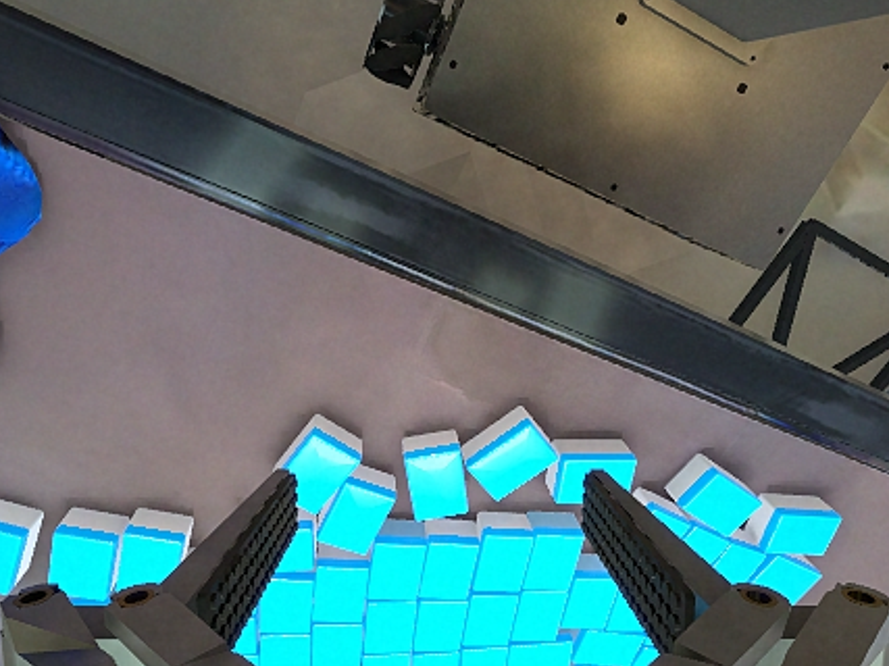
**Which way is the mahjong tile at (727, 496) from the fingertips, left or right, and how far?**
Lining my fingers up with the mahjong tile at (727, 496) takes a sideways move of 204 mm right.

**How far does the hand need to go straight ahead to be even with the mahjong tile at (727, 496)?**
In the pointing direction, the distance still to close between the jaws and the mahjong tile at (727, 496) is 179 mm.

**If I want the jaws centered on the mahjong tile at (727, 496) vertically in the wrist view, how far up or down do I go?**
For the arm to point straight at the mahjong tile at (727, 496), its up/down shift in the gripper's own frame is 75 mm down.

